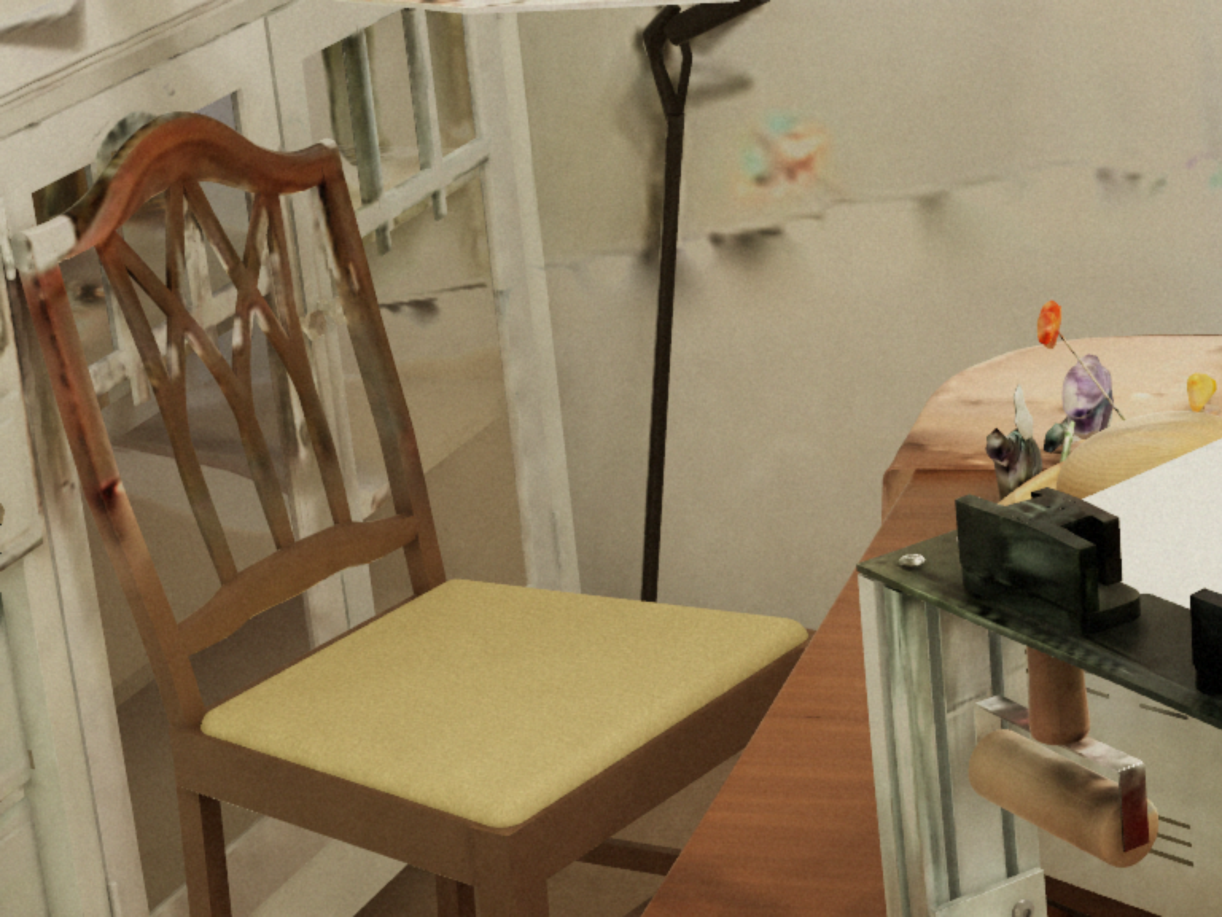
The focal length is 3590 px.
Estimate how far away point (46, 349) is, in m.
3.19
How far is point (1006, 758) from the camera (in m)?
1.84
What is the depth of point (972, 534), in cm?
180.1
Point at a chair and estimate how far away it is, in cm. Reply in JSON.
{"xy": [468, 777], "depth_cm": 309.7}
